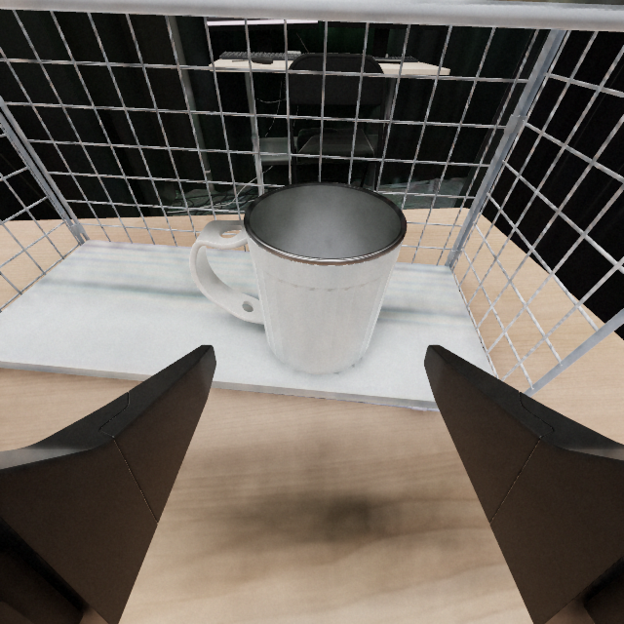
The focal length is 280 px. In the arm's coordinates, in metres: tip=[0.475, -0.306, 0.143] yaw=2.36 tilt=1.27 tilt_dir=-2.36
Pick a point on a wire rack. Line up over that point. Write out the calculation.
Wire rack: pixel (158, 294)
Where the gripper would land: (314, 437)
Offset right in the image ≈ -0.138 m
Offset up in the image ≈ 0.116 m
Image right, in the arm's axes = (cos(yaw), sin(yaw)) = (cos(2.36), sin(2.36)) = (-0.710, 0.704)
Image up, in the arm's axes = (-sin(yaw), cos(yaw)) = (-0.704, -0.710)
Move = offset right · image right + offset up · image up = -0.138 · (-0.710, 0.704) + 0.116 · (-0.704, -0.710) = (0.016, -0.180) m
New position = tip + move = (0.475, -0.306) + (0.016, -0.180) = (0.491, -0.486) m
Distance to move = √(0.016² + (-0.180)²) = 0.181 m
Lined up before moving (within 0.02 m)? 0.181 ≥ 0.02, so no
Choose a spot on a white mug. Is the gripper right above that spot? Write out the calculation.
White mug: pixel (348, 240)
Where the gripper would land: (314, 437)
Offset right in the image ≈ 0.023 m
Offset up in the image ≈ 0.106 m
Image right, in the arm's axes = (cos(yaw), sin(yaw)) = (cos(2.36), sin(2.36)) = (-0.710, 0.704)
Image up, in the arm's axes = (-sin(yaw), cos(yaw)) = (-0.704, -0.710)
Move = offset right · image right + offset up · image up = 0.023 · (-0.710, 0.704) + 0.106 · (-0.704, -0.710) = (-0.091, -0.059) m
New position = tip + move = (0.475, -0.306) + (-0.091, -0.059) = (0.384, -0.365) m
Distance to move = √((-0.091)² + (-0.059)²) = 0.108 m
Lined up (within 0.02 m)? 0.108 ≥ 0.02, so no
